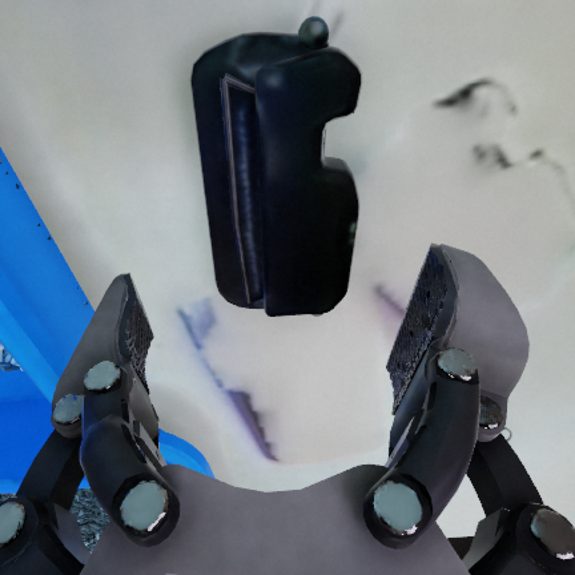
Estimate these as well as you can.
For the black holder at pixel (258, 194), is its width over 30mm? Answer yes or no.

Yes

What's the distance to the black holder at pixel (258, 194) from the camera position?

145mm

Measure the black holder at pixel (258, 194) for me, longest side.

107mm

